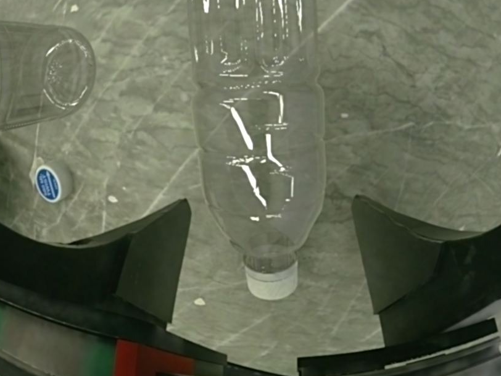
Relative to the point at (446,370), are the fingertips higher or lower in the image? higher
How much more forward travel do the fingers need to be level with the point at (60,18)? 9.5 cm
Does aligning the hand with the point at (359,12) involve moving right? yes
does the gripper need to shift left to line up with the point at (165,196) yes
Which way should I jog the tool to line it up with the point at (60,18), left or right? left
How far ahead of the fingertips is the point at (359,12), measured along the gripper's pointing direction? 8.4 cm
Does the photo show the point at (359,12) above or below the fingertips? above
